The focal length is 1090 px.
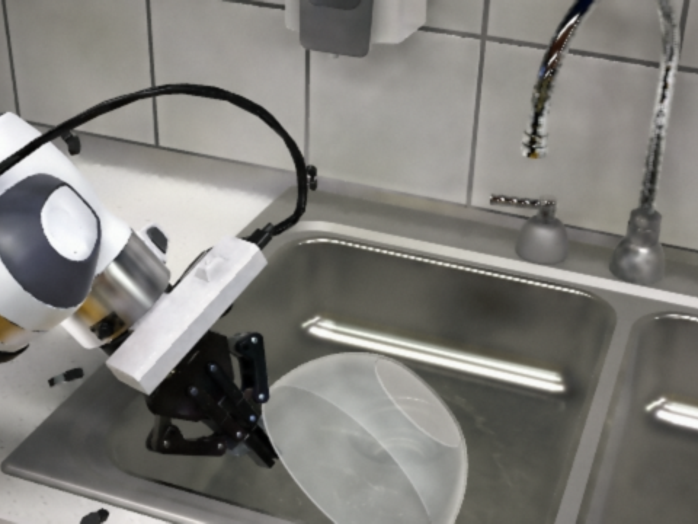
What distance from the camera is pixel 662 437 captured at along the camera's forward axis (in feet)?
3.577

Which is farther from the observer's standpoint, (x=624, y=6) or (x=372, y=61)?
(x=372, y=61)

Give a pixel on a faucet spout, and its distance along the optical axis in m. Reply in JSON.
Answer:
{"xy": [668, 85], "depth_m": 1.023}

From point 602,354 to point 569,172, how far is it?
26.2 cm

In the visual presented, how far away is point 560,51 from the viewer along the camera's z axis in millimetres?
877

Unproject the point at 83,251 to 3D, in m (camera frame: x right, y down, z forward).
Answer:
(-0.175, -0.007, 0.727)

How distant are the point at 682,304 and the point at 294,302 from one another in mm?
414

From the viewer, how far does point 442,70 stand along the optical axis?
119.2 centimetres

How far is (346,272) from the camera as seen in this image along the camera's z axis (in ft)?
3.928

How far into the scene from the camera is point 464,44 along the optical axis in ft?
3.836

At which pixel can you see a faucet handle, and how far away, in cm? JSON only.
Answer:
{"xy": [546, 214], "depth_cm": 112.3}

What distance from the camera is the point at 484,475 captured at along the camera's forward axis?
1.038 m

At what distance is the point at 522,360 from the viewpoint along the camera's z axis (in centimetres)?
115.9

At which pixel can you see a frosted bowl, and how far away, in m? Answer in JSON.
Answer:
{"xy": [384, 462], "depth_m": 0.850}

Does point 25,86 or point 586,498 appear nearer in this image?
point 586,498

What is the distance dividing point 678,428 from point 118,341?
1.931 feet

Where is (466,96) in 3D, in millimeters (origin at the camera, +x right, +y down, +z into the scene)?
(129, -182, 1196)

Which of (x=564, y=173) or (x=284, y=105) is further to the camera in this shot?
(x=284, y=105)

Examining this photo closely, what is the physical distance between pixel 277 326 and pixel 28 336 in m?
0.474

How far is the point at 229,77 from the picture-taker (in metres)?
1.293
